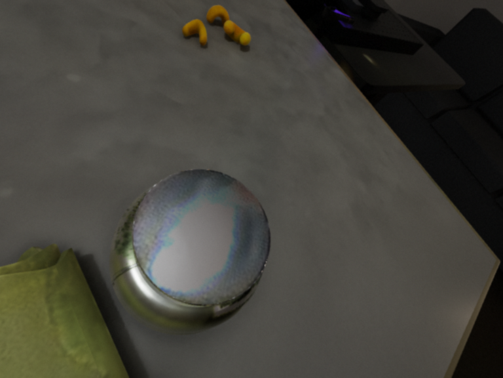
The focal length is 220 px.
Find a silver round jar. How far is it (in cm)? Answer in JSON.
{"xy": [221, 234], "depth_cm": 9.8}
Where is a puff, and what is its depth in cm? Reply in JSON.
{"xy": [190, 30], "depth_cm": 25.8}
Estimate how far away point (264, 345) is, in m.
0.141
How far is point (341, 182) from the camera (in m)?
0.246
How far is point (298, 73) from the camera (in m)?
0.325
